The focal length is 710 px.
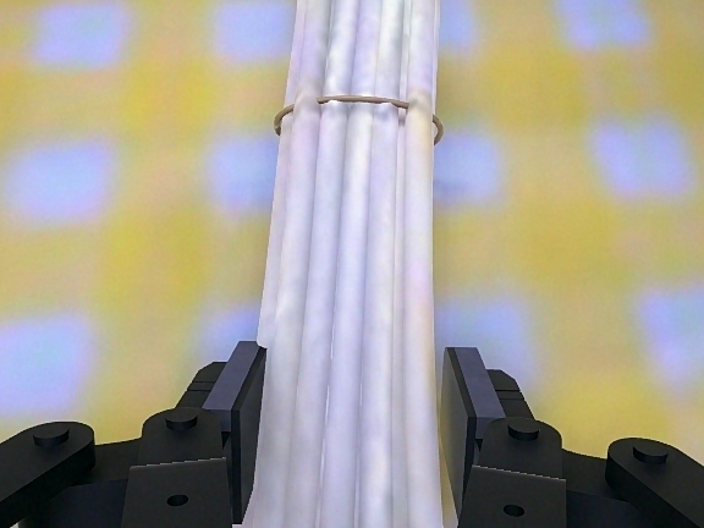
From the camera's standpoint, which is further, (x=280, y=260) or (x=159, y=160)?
(x=159, y=160)

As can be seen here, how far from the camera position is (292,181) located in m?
0.161

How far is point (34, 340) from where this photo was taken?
0.582 feet

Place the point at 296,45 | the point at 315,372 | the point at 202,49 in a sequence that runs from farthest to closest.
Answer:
the point at 202,49, the point at 296,45, the point at 315,372

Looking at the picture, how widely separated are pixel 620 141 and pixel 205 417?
14.6cm

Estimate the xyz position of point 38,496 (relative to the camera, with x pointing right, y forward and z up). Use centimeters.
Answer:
(-4.3, 9.9, -3.2)

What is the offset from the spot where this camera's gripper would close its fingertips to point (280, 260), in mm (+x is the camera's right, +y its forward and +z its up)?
(-17, 5, 29)

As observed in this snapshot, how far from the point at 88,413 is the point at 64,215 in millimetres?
56

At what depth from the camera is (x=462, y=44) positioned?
8.61 inches

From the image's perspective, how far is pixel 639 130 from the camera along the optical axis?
204 millimetres

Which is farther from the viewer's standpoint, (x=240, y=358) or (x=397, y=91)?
(x=397, y=91)

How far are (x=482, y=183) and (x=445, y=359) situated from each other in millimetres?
63

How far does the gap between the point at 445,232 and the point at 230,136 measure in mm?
68

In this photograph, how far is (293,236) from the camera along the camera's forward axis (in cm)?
15.5

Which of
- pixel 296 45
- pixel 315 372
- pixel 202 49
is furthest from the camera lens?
pixel 202 49

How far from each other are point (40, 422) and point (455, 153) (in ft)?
0.417

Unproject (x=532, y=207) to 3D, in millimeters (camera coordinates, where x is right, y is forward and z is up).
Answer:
(49, 193, 16)

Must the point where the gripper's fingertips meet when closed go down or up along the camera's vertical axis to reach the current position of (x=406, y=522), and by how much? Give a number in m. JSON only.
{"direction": "down", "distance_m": 0.021}

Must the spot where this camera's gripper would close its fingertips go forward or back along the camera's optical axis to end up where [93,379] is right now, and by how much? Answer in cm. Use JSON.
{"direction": "forward", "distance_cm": 1.9}

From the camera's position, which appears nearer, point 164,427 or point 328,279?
point 164,427

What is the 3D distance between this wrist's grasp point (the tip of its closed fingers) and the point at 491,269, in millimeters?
54

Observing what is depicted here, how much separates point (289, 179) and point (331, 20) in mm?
53

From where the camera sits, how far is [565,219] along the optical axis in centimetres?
19.1

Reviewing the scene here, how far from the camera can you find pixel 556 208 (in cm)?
19.3

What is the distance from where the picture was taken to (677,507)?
3.67 inches

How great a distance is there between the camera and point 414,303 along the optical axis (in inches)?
5.82

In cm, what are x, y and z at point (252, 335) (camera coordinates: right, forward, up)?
(-2.5, 17.7, -1.8)
